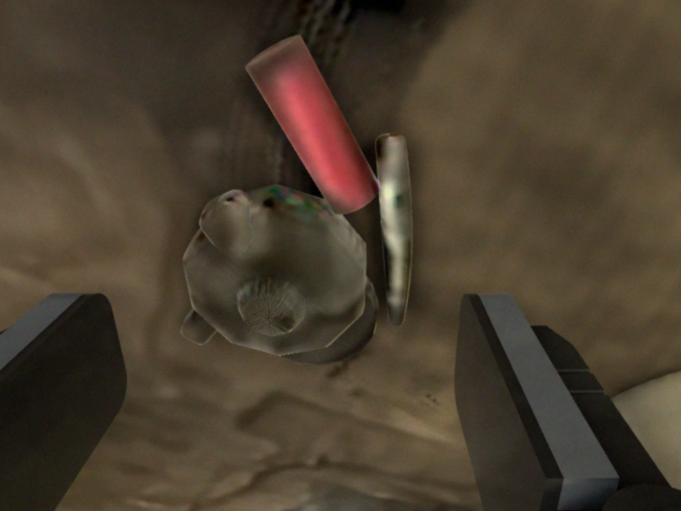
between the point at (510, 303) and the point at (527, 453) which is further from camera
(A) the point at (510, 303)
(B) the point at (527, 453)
(A)
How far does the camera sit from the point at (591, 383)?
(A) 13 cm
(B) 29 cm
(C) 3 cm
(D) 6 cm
(D)
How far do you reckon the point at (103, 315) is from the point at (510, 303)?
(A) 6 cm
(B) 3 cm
(A)
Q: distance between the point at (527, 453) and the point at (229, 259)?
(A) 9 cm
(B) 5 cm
(B)
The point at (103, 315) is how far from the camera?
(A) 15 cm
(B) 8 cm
(B)
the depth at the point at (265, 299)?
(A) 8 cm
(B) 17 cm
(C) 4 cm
(A)
